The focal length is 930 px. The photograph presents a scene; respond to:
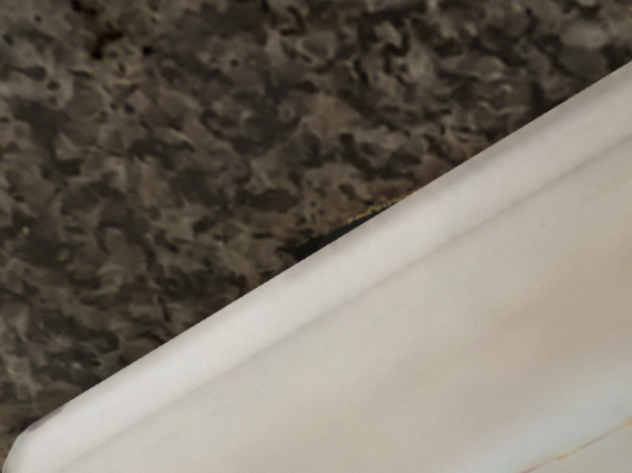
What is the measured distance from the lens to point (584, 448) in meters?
0.270

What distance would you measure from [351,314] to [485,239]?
0.133 ft

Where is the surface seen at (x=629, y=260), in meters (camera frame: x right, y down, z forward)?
(0.081, 0.006, 0.243)

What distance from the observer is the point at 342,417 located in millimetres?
265

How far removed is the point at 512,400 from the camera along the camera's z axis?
26.2 centimetres

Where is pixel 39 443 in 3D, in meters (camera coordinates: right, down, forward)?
(-0.081, 0.061, 0.271)

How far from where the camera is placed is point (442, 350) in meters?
0.255

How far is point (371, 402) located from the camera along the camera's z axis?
0.861ft

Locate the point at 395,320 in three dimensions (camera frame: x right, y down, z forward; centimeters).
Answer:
(2.1, 2.2, 25.1)

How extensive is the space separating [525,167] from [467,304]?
0.132ft

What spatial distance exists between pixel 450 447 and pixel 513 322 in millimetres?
44

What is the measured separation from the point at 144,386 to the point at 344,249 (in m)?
0.070

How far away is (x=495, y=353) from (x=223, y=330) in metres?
0.074

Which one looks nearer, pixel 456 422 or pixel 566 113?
pixel 566 113

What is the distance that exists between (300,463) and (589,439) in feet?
0.272

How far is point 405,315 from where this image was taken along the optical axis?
25.0 cm

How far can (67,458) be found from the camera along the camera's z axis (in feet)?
0.897

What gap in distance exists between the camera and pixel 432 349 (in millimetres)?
255

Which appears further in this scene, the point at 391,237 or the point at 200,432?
the point at 200,432

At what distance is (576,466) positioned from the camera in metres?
0.273
